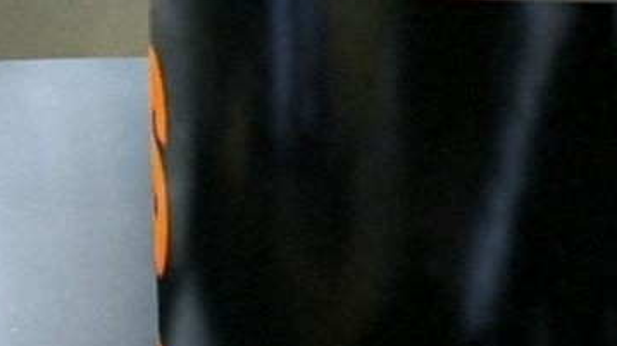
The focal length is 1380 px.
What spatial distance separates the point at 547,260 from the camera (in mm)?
102

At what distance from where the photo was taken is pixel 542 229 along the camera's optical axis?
10.2cm

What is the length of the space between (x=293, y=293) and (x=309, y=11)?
0.02 metres

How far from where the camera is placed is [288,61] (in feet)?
0.35

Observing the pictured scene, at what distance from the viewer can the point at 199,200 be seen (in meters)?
0.12

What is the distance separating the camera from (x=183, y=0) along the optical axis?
115 mm

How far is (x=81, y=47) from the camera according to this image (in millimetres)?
1439

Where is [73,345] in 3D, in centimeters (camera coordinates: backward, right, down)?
(-51.6, -8.8, 6.5)

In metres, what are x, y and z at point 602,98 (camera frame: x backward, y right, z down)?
(-0.099, 0.021, -0.005)

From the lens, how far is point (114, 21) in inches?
57.48

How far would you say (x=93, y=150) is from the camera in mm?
767

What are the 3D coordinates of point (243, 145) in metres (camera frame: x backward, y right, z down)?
(-0.112, -0.005, -0.002)

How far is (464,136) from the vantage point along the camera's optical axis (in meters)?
0.10
